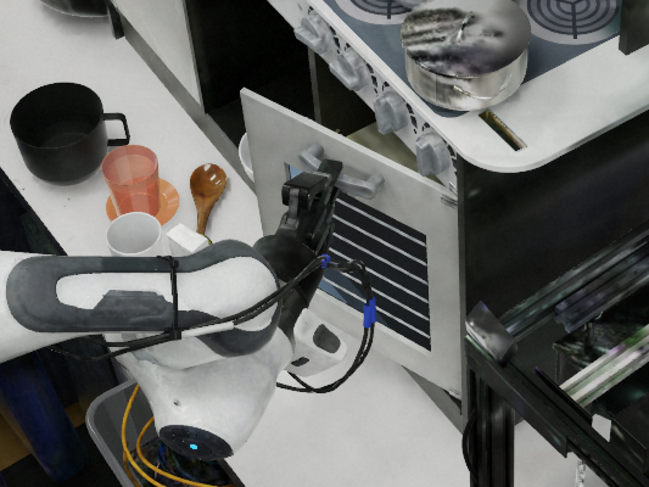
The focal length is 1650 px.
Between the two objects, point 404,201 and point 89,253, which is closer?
point 404,201

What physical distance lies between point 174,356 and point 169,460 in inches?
34.92

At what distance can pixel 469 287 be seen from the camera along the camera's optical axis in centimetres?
168.8

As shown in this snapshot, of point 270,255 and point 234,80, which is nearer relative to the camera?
point 270,255

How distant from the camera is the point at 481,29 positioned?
5.031ft

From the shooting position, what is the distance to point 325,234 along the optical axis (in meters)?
1.653

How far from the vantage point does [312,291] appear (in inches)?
62.41

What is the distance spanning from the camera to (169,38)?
2193 millimetres

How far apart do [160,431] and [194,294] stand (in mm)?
170

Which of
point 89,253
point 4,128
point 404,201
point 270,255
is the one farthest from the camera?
point 4,128

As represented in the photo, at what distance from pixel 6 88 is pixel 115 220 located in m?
0.408

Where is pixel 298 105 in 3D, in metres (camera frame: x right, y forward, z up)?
(-0.034, 2.205, 0.184)

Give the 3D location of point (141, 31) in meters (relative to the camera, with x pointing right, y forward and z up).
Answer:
(-0.254, 2.298, 0.296)

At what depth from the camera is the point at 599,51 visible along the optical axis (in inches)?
62.59

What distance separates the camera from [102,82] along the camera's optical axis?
2380 mm

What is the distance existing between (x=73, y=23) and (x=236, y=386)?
1.132 meters

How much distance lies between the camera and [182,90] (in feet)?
7.525
